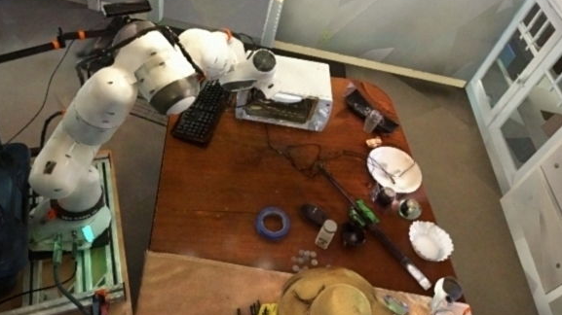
the blue masking tape at x=270, y=235 est. width:
0.11 m
closer to camera (the blue masking tape at x=270, y=235 vs the white plate at x=395, y=158):
The blue masking tape
